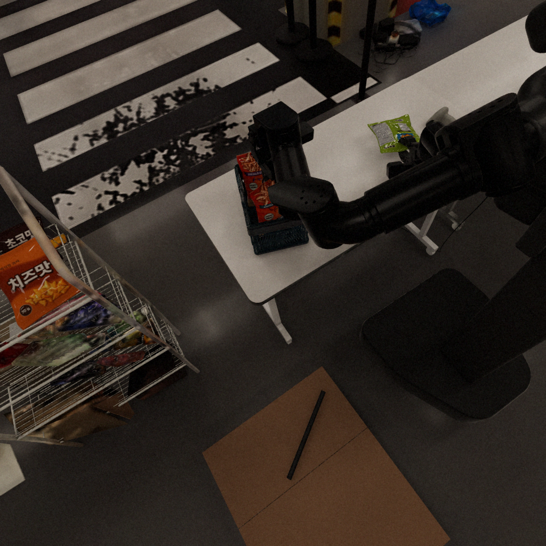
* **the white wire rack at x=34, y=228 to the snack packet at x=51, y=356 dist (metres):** 0.5
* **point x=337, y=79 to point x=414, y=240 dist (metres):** 1.7
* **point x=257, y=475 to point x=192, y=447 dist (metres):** 0.4
